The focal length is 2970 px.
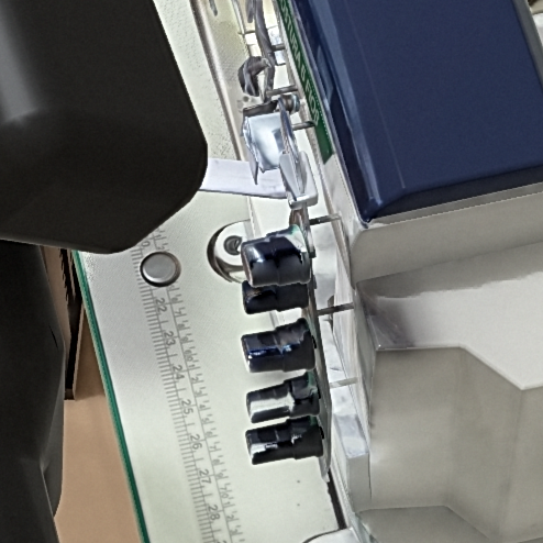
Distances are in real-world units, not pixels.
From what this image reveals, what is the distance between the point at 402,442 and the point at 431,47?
0.817 ft

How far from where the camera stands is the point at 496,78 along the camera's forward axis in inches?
64.88

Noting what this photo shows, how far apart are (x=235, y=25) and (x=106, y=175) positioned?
0.785m

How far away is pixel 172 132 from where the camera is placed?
1174mm

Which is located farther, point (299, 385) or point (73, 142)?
point (299, 385)

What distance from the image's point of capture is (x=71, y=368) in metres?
2.659

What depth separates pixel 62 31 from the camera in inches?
45.56

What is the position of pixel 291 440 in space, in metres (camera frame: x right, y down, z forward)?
(0.012, 0.097, 1.712)

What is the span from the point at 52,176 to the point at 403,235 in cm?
53.5

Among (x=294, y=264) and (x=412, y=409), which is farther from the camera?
(x=412, y=409)

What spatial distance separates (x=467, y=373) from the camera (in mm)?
1680

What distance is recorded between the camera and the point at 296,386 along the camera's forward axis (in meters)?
1.691

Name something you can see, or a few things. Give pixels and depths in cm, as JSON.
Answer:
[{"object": "tension knob", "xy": [280, 441], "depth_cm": 171.3}]

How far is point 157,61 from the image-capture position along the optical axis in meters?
1.193

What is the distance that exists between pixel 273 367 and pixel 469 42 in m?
0.212

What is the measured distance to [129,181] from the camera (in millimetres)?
1161

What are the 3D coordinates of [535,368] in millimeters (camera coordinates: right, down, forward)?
(147, 54, 1652)
